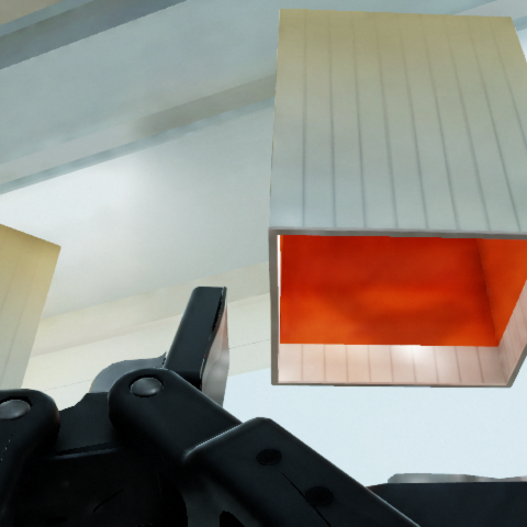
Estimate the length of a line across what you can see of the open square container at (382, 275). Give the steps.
Physical size ≈ 11.2 cm
Opposite edges: (424, 387), (428, 14)
Apparent size = √((428 - 424)² + (387 - 14)²) = 373 px
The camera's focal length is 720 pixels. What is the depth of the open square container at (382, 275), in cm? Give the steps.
Distance = focal length × physical size / apparent size = 720 × 11.2 / 373 = 21.6 cm
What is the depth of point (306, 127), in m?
0.183
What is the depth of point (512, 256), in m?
0.211
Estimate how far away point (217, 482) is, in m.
0.085
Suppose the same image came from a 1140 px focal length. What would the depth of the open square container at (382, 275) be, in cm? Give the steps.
Distance = focal length × physical size / apparent size = 1140 × 11.2 / 373 = 34.2 cm
